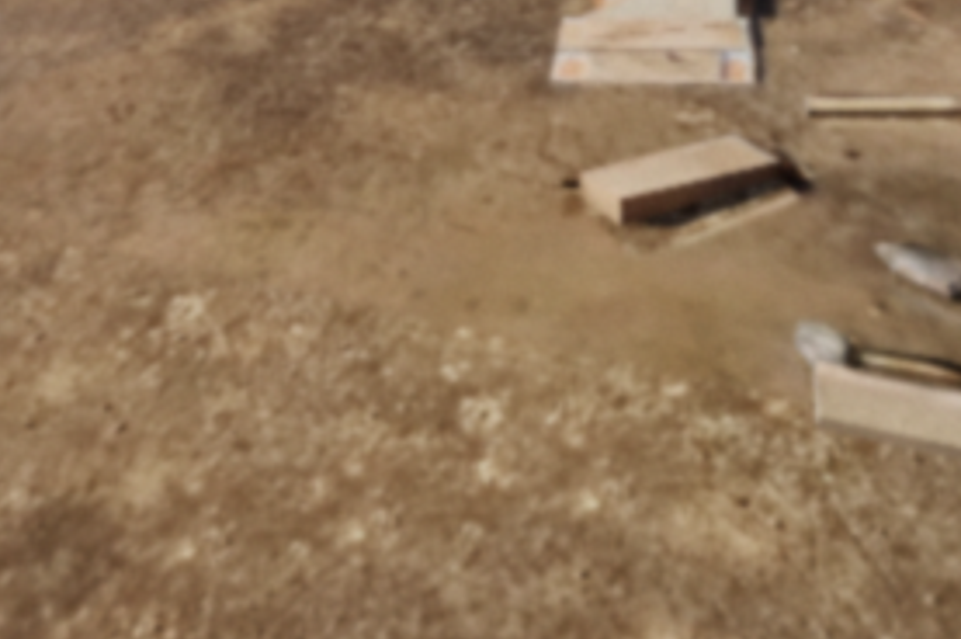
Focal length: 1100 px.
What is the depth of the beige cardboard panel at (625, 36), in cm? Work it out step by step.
Physical size ≈ 30.1 cm
Opposite edges: (559, 36), (741, 36)
Apparent size = 741 - 559 = 182 px
Depth = focal length · physical size / apparent size = 1100 · 30.1 / 182 = 181.9 cm
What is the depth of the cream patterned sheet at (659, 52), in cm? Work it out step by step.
Physical size ≈ 31.9 cm
Opposite edges: (555, 52), (752, 52)
Apparent size = 752 - 555 = 197 px
Depth = focal length · physical size / apparent size = 1100 · 31.9 / 197 = 178.1 cm
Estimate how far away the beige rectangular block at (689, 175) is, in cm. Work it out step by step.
Physical size ≈ 26.4 cm
Opposite edges: (590, 201), (773, 153)
Apparent size = √((773 - 590)² + (201 - 153)²) = 189 px
Depth = focal length · physical size / apparent size = 1100 · 26.4 / 189 = 153.7 cm
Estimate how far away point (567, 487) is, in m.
1.13
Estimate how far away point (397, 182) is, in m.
1.60
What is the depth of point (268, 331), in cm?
137.9
